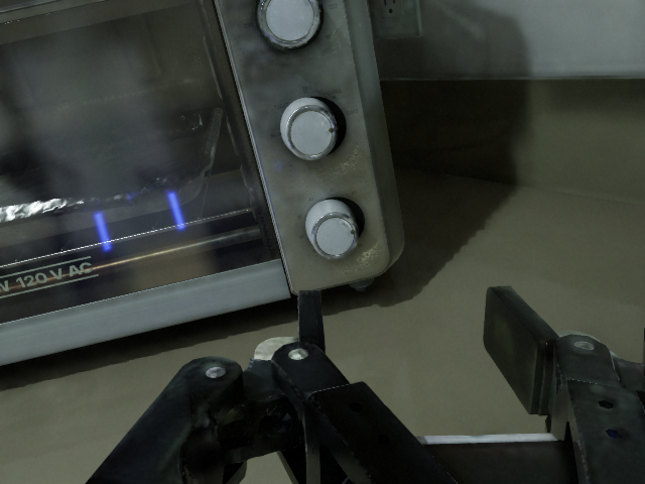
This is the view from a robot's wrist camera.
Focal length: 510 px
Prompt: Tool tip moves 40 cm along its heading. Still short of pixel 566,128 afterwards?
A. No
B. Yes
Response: A

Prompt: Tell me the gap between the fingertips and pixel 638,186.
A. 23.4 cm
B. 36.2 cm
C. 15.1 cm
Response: B

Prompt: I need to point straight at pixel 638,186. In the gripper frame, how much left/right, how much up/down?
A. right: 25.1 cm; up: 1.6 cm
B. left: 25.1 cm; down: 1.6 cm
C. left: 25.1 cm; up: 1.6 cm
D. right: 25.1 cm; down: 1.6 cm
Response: D

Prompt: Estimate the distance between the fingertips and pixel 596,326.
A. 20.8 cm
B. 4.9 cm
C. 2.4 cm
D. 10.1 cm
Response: A

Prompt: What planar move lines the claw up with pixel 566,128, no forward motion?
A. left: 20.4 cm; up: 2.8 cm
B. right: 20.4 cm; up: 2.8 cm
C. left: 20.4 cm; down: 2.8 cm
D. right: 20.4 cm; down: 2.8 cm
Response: B

